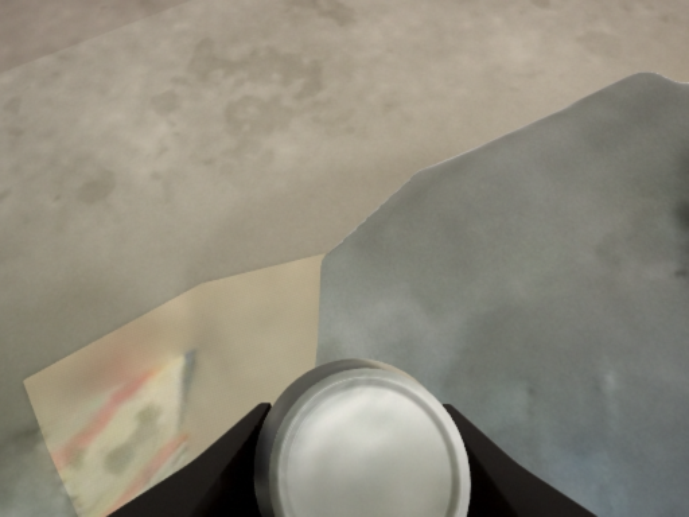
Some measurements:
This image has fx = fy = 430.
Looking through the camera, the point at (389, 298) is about 21.3cm away.
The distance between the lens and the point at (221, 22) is 62.4cm.
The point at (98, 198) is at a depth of 50.9cm.
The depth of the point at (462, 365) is 19.4cm.
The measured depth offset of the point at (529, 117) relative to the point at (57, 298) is 7.8cm.
